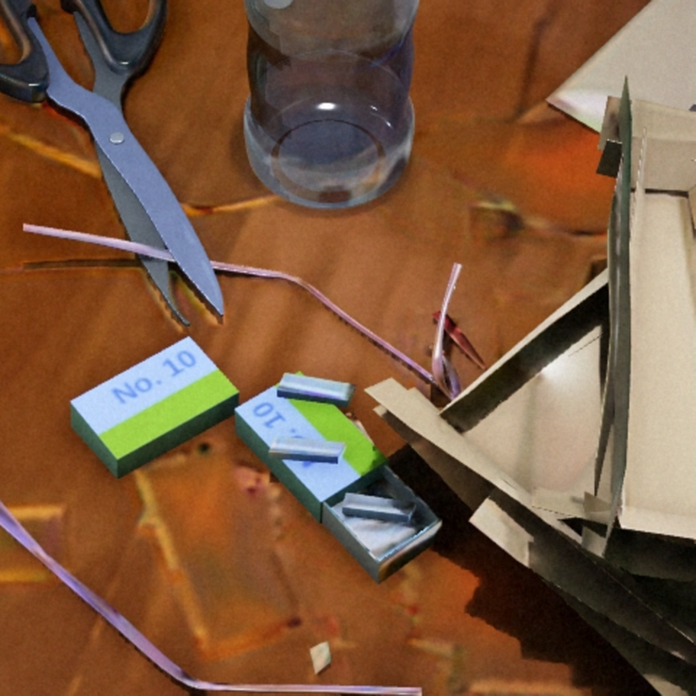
If you measured the staple box at (121, 437) with a tape, what would you get along its longest side? Give it in centimetres. A rough figure will do. Number only.

6

Quick check: width of the staple box at (121, 437)? Give it in centimetres. A rough figure will do. Number only.

3

Give an estimate of the distance between the staple box at (121, 437) and the clear water bottle at (303, 96). Give it in centimetres. A rough figure will do. Number only.

14

